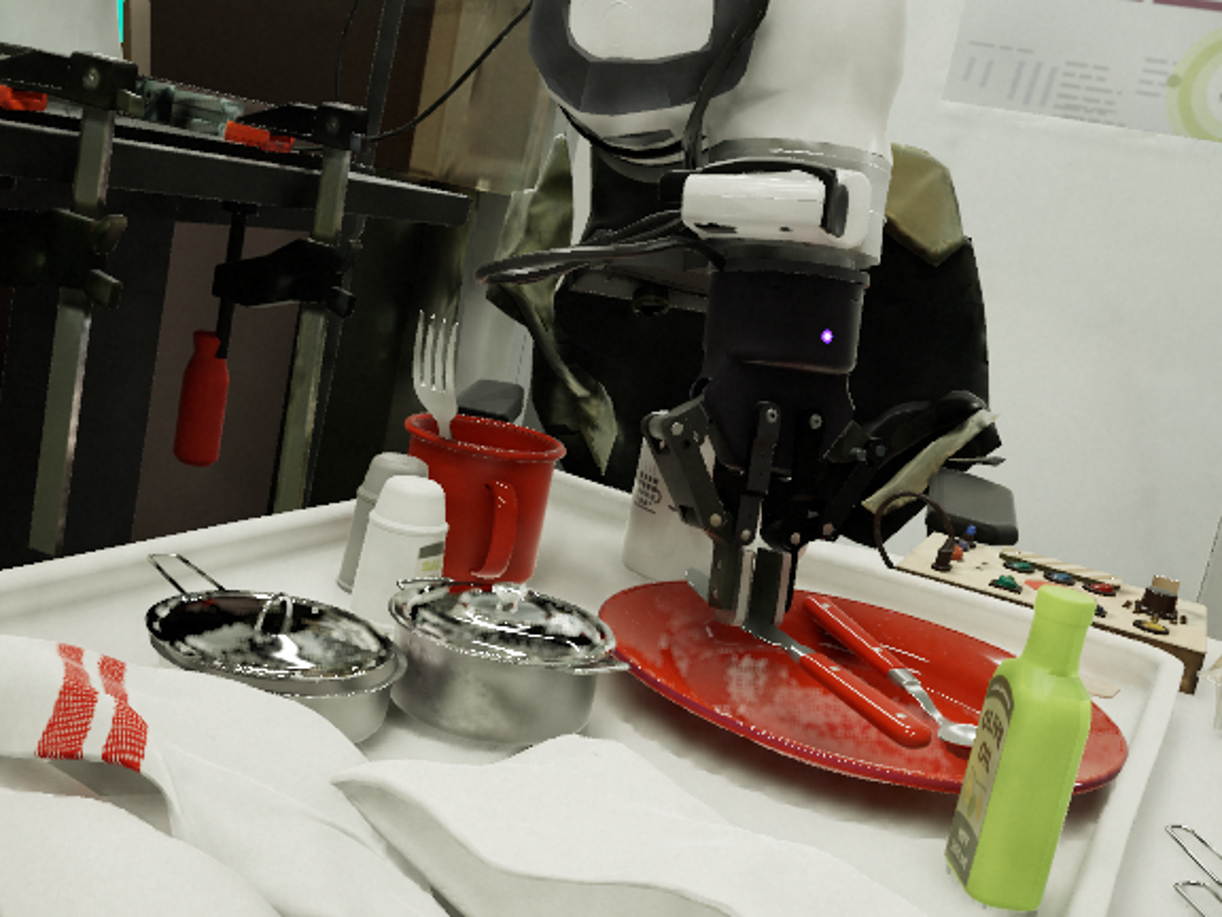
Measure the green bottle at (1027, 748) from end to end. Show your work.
Actual size ≈ 11.9 cm
Edges: (986, 903), (1070, 588)
Apparent size = √((1070 - 986)² + (903 - 588)²) = 326 px
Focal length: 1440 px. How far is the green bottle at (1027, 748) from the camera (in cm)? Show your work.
Distance = focal length · actual size / apparent size = 1440 · 11.9 / 326 = 52.6 cm
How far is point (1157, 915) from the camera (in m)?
0.561
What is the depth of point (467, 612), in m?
0.595
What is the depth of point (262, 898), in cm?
36.2
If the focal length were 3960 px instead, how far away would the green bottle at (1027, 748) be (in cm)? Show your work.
Distance = focal length · actual size / apparent size = 3960 · 11.9 / 326 = 144.6 cm
